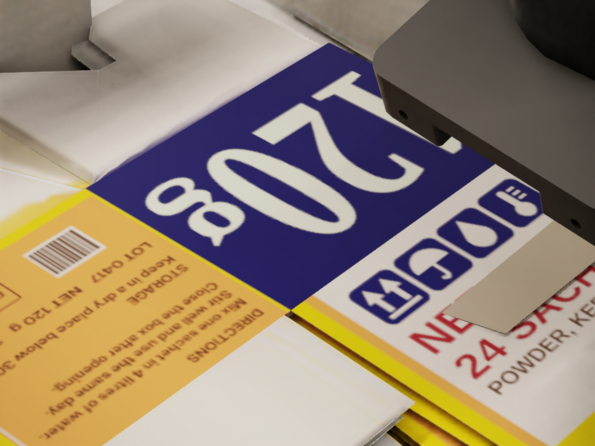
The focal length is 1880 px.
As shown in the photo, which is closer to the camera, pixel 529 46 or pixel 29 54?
pixel 529 46

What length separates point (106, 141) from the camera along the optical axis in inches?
19.75

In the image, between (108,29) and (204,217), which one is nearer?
(204,217)

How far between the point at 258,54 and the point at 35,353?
0.138 m

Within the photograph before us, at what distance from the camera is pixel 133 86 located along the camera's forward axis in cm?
52.3

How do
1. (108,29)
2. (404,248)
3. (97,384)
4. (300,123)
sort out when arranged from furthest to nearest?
(108,29), (300,123), (404,248), (97,384)

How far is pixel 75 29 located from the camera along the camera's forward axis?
0.543 meters

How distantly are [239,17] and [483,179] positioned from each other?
102 millimetres

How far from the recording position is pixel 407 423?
0.430 m

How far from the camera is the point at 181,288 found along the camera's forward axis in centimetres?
45.3

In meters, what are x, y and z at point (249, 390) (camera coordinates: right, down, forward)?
(-0.011, 0.038, 0.425)

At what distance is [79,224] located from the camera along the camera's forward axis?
0.472 metres

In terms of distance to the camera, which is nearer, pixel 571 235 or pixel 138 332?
pixel 138 332

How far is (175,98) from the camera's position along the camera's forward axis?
51.8 centimetres

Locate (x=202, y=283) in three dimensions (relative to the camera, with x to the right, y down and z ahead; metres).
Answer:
(-0.023, 0.015, 0.455)

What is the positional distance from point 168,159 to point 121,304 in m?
0.060

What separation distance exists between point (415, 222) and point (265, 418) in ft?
0.265

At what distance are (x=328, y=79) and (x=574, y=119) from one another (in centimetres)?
17.5

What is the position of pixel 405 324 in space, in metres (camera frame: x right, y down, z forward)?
(0.026, 0.024, 0.446)

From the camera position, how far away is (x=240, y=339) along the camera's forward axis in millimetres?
439

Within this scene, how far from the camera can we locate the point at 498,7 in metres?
0.379

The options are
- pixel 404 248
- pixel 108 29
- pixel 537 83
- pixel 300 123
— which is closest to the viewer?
pixel 537 83

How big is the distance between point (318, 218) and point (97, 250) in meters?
0.056
